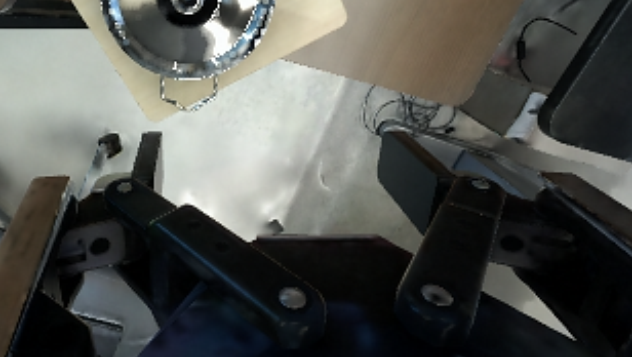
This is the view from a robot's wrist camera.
[request] Report the depth value at the spot at (x=374, y=339). [m]
[reply] 0.08
[request] Report the depth value at the spot at (x=9, y=308). [m]
[reply] 0.06
[request] Report the depth value at the spot at (x=583, y=19). [m]
[reply] 1.29
[request] Report the depth value at the spot at (x=505, y=179). [m]
[reply] 1.23
[request] Report the depth value at the spot at (x=362, y=154). [m]
[reply] 1.33
